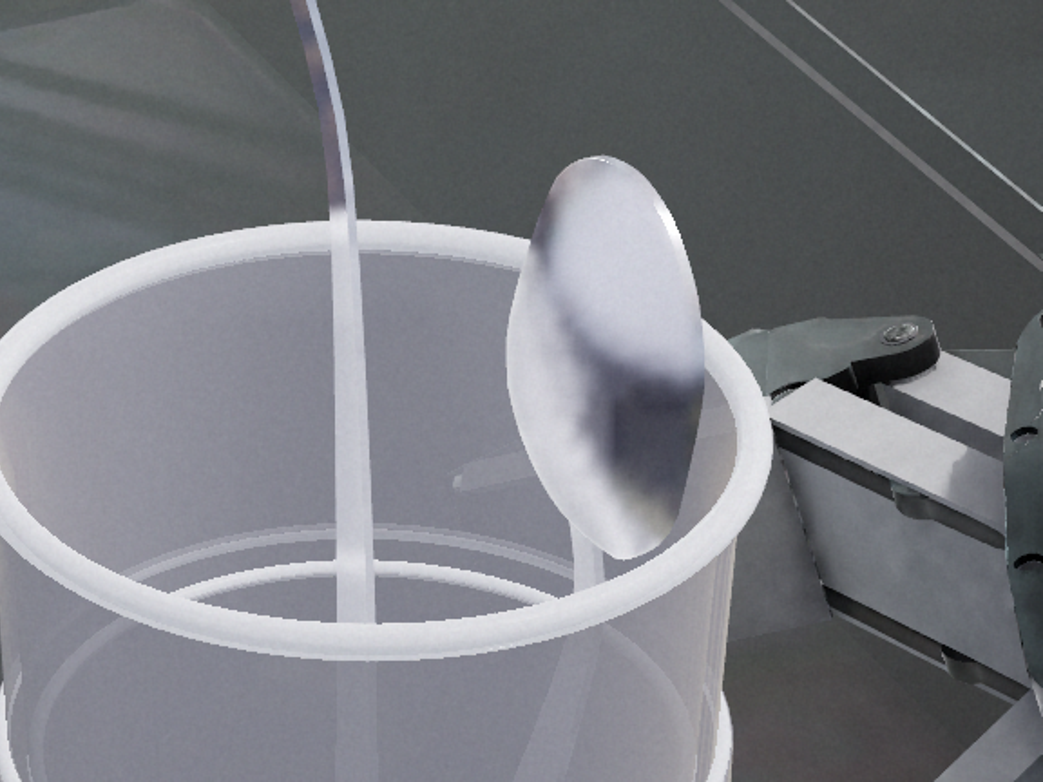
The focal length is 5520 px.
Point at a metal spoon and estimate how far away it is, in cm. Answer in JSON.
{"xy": [607, 333], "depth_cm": 50.8}
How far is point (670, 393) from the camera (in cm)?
50.6
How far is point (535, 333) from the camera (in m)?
0.52
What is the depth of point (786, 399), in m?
0.62
